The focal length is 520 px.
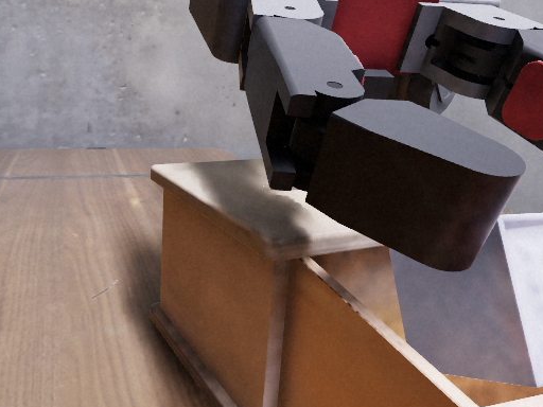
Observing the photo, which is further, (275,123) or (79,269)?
(79,269)

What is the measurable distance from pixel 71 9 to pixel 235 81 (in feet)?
1.11

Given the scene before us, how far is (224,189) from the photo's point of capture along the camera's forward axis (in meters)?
0.29

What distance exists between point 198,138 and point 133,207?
0.42 metres

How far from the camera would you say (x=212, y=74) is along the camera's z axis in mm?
984

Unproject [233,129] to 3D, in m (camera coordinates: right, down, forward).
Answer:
(-0.077, -0.147, 1.031)

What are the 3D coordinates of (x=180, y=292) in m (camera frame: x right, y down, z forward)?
(-0.058, 0.056, 0.329)

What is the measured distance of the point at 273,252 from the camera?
0.734ft

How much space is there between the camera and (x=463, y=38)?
1.043ft

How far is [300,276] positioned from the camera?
0.775 feet

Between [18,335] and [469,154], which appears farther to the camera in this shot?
[18,335]

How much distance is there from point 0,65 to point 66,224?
0.48 metres

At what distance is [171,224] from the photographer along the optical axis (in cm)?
33.3

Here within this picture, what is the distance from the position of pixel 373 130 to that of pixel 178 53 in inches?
33.19

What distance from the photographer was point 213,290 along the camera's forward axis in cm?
28.8

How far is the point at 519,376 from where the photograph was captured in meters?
0.19

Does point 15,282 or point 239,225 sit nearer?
point 239,225
